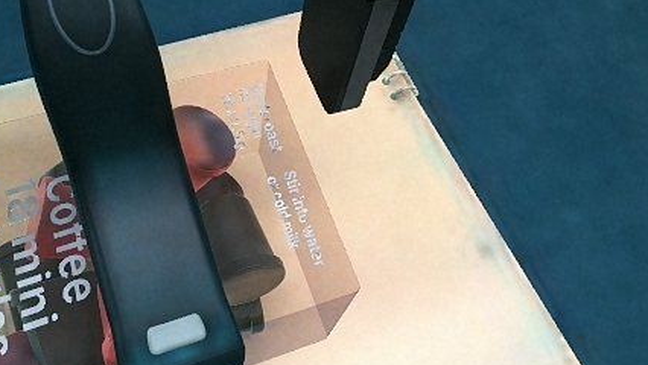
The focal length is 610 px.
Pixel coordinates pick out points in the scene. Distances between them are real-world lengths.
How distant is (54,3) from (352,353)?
0.16 metres

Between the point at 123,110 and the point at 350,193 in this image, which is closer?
the point at 123,110

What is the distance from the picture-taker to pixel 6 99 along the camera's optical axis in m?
0.27

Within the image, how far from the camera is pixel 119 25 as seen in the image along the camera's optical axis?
0.496ft

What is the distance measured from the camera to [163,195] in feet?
0.45

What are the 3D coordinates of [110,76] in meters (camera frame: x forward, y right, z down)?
(0.145, -0.050, -0.025)

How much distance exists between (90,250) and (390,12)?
81 mm

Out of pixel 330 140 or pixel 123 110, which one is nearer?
pixel 123 110

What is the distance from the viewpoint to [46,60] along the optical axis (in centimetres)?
14.4

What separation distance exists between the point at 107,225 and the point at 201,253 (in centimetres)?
2.1

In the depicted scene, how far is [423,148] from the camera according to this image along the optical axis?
0.29 m

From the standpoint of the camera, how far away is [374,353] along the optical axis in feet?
0.80

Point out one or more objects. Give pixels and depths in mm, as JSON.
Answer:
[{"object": "black stapler", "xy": [102, 114], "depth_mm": 141}]

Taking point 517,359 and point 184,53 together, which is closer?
point 517,359

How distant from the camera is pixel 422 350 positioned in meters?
0.25

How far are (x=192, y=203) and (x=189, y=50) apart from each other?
0.17 metres

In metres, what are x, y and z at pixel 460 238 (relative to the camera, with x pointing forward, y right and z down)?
(0.272, 0.061, 0.025)

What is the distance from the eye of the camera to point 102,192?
5.32 inches
